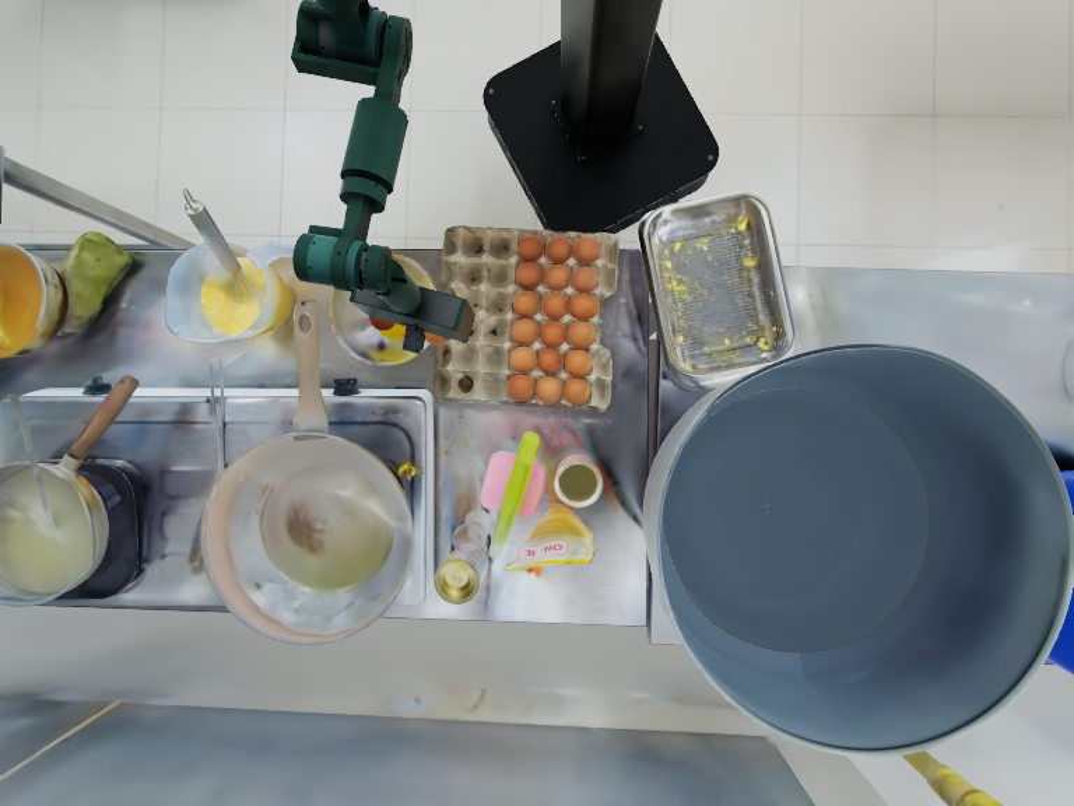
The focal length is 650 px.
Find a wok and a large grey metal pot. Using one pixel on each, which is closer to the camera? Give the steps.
Wok: at (281, 522), depth: about 101.7 cm
Large grey metal pot: at (800, 545), depth: about 112.0 cm
Compare the depths: 101.7 < 112.0
Closer: wok
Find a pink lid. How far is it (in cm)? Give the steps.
Pixel: (498, 477)
Opposite edges: (487, 507), (505, 452)
Size in the image = sqrt((505 - 487)^2 + (507 - 452)^2) = 58 px
Real size: about 9.6 cm
Distance from the camera = focal length * real size / size in the image = 650 * 9.6 / 58 = 107.6 cm
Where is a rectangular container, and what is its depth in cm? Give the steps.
Pixel: (718, 258)
Opposite edges: (701, 197), (738, 370)
Size in the image = sqrt((738 - 701)^2 + (370 - 197)^2) = 177 px
Real size: about 29.3 cm
Distance from the camera = focal length * real size / size in the image = 650 * 29.3 / 177 = 107.6 cm
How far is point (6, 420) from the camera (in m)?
1.057
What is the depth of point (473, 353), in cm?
114.7
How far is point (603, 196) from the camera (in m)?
1.623
